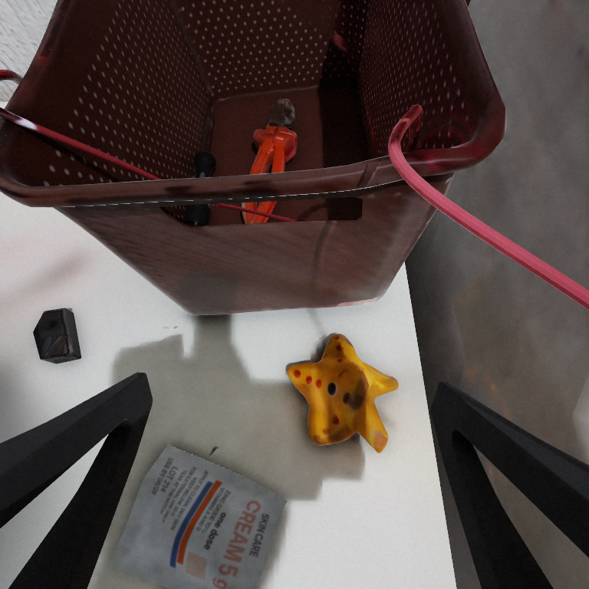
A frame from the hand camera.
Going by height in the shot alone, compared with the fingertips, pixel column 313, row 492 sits lower.
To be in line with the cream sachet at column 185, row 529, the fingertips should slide 59 mm to the left.
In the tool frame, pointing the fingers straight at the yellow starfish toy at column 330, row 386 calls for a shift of 22 mm to the right and 59 mm down.
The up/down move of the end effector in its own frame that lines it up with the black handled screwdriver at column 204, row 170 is 44 mm up.
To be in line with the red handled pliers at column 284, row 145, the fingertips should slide 11 mm to the left.
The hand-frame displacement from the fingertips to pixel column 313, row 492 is 12 mm to the right, 112 mm down and 29 mm forward.
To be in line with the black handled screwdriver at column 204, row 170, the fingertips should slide 80 mm to the left.
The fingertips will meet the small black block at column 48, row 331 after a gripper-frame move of 171 mm to the left, 47 mm down and 99 mm forward.
